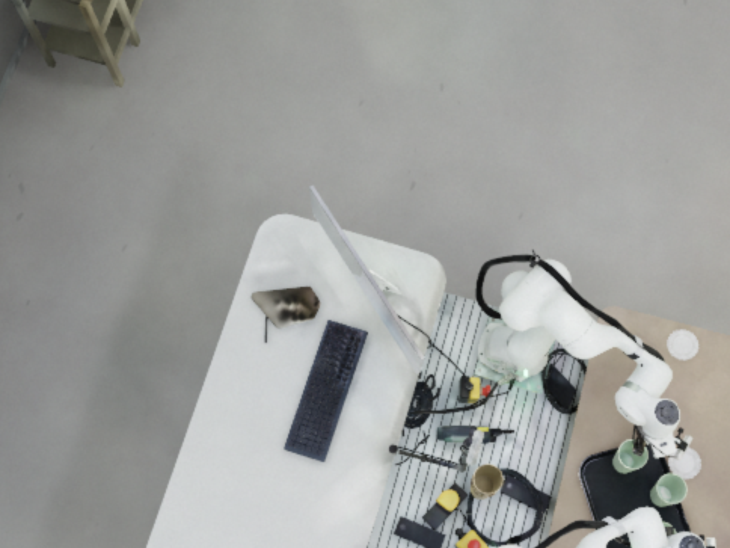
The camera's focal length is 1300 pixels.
The camera is separated from the green cup at (668, 494) by 3.9 meters.
The camera is separated from the monitor at (332, 230) by 3.9 meters.
The camera is separated from the keyboard at (309, 420) by 4.1 meters.
The camera is separated from the surface at (341, 357) by 4.1 meters.
The camera is separated from the surface at (299, 532) by 4.0 meters.
